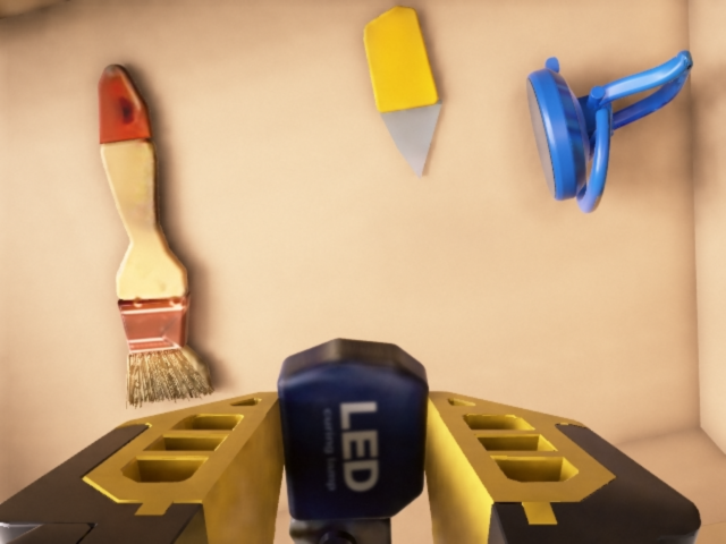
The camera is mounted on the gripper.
In the depth comparison of the blue suction cup at pixel (554, 108) and the wooden paintbrush at pixel (151, 269), the closer one is the blue suction cup.
In the depth comparison of the spot at (630, 419) and the spot at (368, 487), the closer one is the spot at (368, 487).
In the depth comparison of the spot at (613, 316) and the spot at (540, 19), the closer one is the spot at (540, 19).
Along the camera's viewing axis, the spot at (655, 235) is 31 cm out.
The spot at (244, 155) sits 29 cm from the camera.
